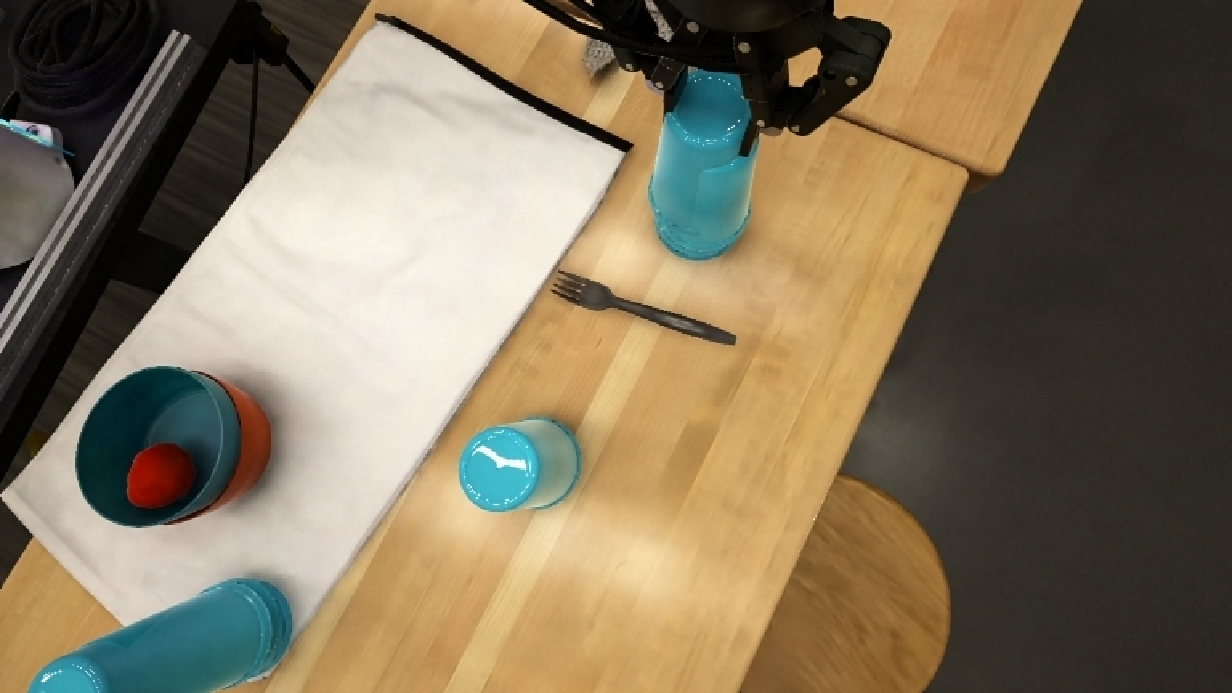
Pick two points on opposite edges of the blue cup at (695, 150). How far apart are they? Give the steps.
True size ≈ 4.9 cm
Edge pixels: (659, 140), (732, 161)
Apparent size = √((732 − 659)² + (161 − 140)²) = 76 px
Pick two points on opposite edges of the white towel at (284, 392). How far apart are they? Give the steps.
True size ≈ 58.6 cm
Edge pixels: (112, 614), (521, 88)
Apparent size = √((521 − 112)² + (614 − 88)²) = 666 px
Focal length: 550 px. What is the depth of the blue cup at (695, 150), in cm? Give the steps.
Distance from the camera = focal length × true size / apparent size = 550 × 4.9 / 76 = 35.5 cm
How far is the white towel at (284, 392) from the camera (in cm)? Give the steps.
Distance from the camera = focal length × true size / apparent size = 550 × 58.6 / 666 = 48.4 cm
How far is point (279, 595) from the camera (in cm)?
45.7
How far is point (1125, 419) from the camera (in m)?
1.356
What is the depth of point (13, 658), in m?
0.471
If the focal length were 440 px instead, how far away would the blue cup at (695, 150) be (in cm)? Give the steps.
Distance from the camera = focal length × true size / apparent size = 440 × 4.9 / 76 = 28.4 cm
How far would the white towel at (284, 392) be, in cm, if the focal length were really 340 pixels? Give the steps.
Distance from the camera = focal length × true size / apparent size = 340 × 58.6 / 666 = 29.9 cm
